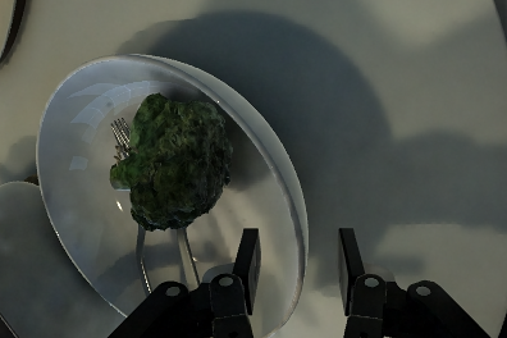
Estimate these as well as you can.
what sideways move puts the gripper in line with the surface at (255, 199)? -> 2.4 cm left
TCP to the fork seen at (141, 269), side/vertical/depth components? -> 9.5 cm left, 3.3 cm down and 1.9 cm forward
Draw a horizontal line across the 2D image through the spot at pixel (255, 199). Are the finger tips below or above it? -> below
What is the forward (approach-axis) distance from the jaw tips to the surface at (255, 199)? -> 3.7 cm
